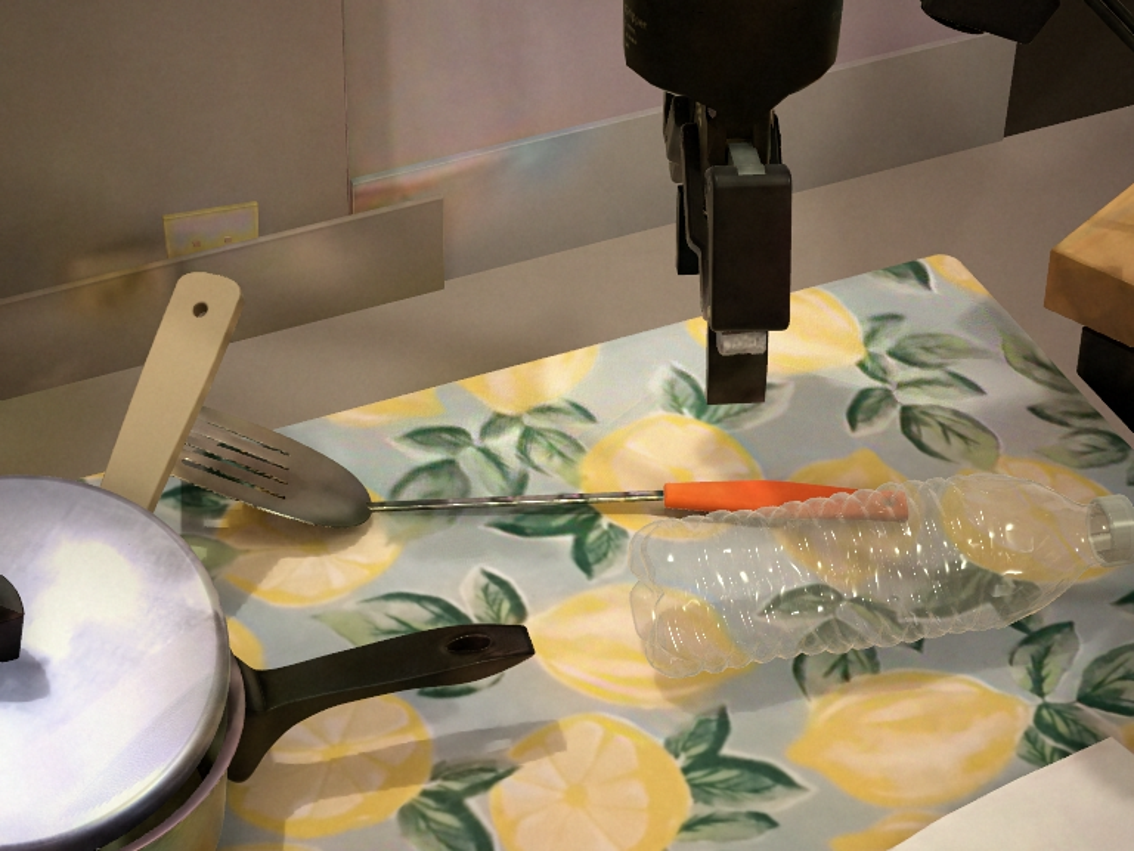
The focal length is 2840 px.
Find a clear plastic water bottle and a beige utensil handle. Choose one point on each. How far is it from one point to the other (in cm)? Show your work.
Clear plastic water bottle: at (696, 599), depth ~ 105.4 cm
Beige utensil handle: at (145, 464), depth ~ 105.9 cm
Offset across the image ~ 21.1 cm
Depth offset = 105.9 - 105.4 = 0.5 cm
Distance = sqrt(offset across the image**2 + depth offset**2) = sqrt(21.1**2 + 0.5**2) = 21.1 cm
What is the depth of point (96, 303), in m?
2.383
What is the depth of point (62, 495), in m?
1.026
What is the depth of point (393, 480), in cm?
118.2
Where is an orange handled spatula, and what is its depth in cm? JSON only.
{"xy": [334, 495], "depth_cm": 116.1}
